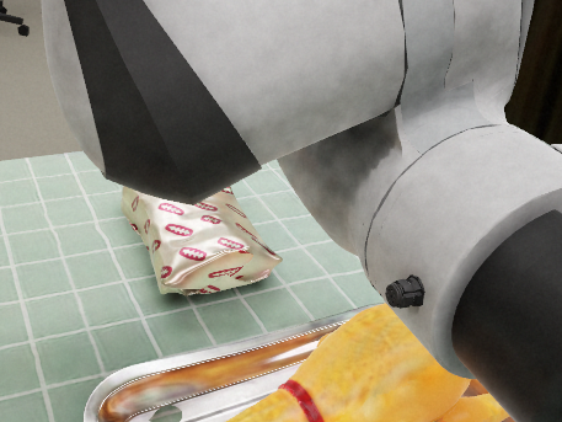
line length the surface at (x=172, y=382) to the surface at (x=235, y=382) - 4.4 cm.
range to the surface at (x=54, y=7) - 21.2 cm.
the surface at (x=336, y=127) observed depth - 25.3 cm.
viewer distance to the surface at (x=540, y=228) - 22.1 cm.
